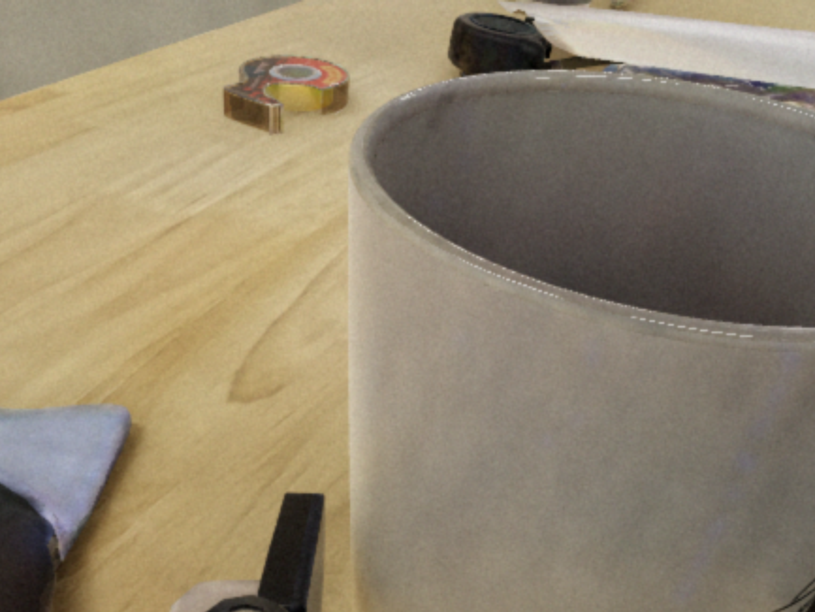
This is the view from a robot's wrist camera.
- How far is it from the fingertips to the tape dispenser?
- 38.7 centimetres.
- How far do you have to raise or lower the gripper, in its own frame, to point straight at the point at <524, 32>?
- Up 11.3 centimetres.
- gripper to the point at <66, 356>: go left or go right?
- Left.
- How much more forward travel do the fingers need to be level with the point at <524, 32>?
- 42.1 centimetres.
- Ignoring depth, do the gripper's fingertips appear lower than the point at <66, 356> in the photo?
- Yes.
